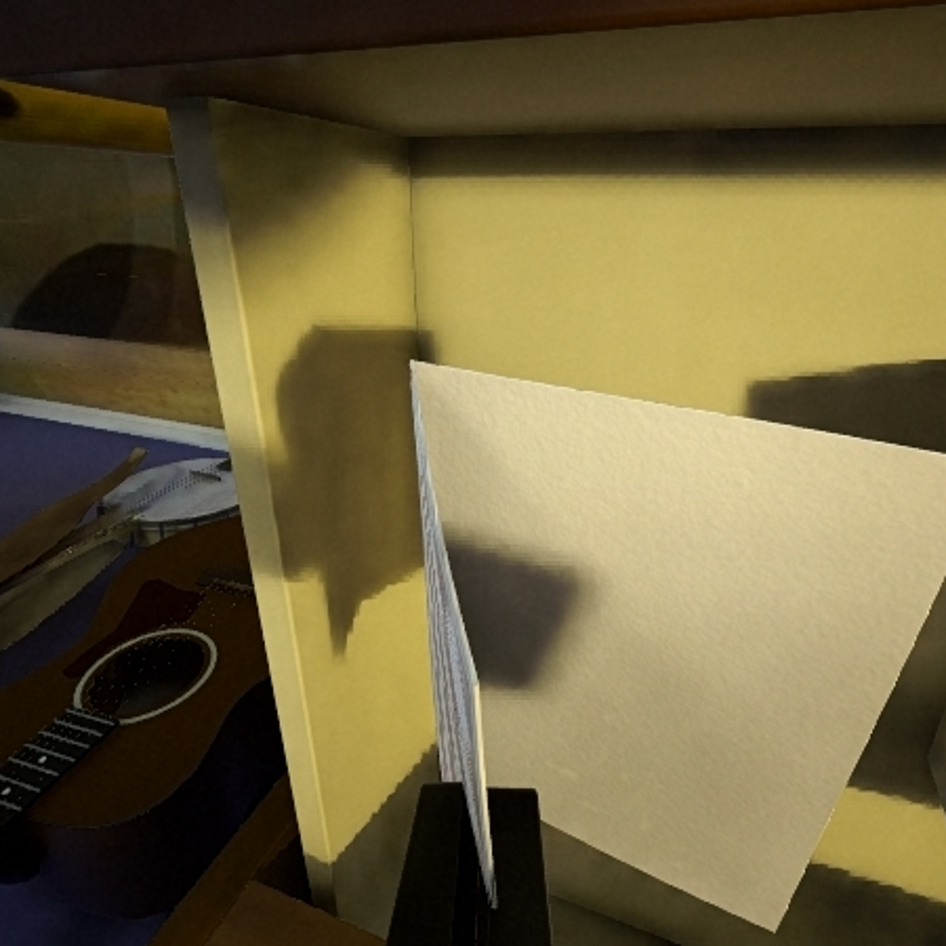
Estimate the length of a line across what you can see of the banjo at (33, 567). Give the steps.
True size ~ 13.7 cm
Edge pixels: (12, 531), (58, 609)
Apparent size = sqrt((58 - 12)**2 + (609 - 531)**2) = 91 px
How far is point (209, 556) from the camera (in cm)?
80.2
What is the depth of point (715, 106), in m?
0.122
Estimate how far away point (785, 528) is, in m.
0.067
